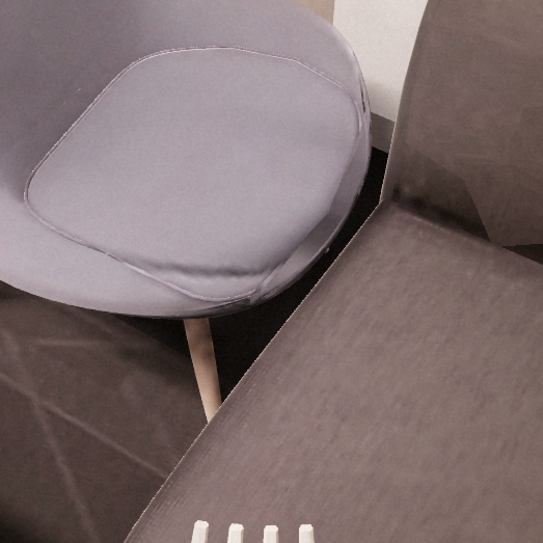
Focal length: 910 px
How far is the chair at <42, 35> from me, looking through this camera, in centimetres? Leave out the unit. 149.0
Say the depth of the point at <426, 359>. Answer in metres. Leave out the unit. 1.175
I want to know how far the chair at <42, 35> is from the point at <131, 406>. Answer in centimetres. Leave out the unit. 64.1
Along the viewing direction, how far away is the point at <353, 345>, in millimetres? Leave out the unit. 1183
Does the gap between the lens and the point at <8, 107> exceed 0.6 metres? yes
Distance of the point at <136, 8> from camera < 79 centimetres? no
